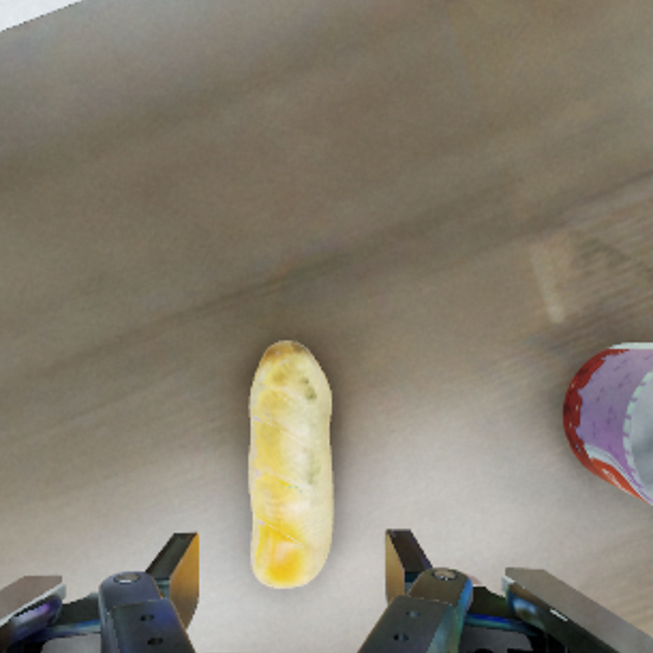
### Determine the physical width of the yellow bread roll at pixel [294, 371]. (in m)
Roughly 0.03 m.

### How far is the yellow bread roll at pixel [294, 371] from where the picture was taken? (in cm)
The yellow bread roll at pixel [294, 371] sits about 23 cm away.

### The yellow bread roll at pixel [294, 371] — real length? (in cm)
Best guess, 10 cm.

